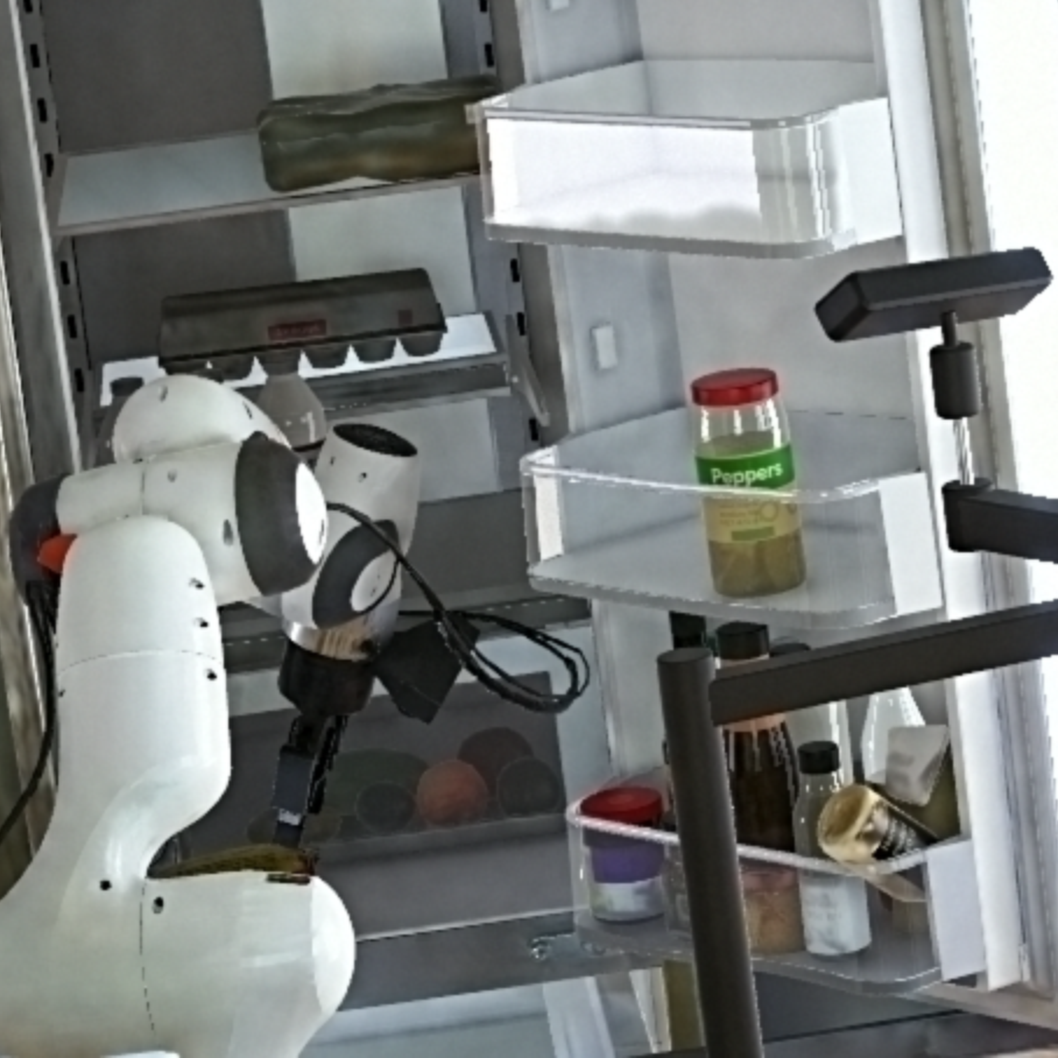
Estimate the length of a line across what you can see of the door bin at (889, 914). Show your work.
True span ≈ 9.6 cm
Edge pixels: (859, 864), (864, 994)
Span in pixels = √((864 - 859)² + (994 - 864)²) = 130 px
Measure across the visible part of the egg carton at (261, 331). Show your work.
True span ≈ 25.0 cm
Edge pixels: (156, 343), (442, 311)
Span in pixels = √((442 - 156)² + (343 - 311)²) = 288 px
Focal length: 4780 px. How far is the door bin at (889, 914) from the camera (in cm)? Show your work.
Distance from the camera = focal length · true span / span in pixels = 4780 · 9.6 / 130 = 353.0 cm
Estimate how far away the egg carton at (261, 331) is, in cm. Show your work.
Distance from the camera = focal length · true span / span in pixels = 4780 · 25.0 / 288 = 414.9 cm
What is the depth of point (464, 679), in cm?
397.8
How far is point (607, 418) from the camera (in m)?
3.647
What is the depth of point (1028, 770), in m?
3.449
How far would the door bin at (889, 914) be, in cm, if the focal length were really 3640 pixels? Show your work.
Distance from the camera = focal length · true span / span in pixels = 3640 · 9.6 / 130 = 268.8 cm
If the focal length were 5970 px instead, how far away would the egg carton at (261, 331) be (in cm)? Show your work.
Distance from the camera = focal length · true span / span in pixels = 5970 · 25.0 / 288 = 518.2 cm
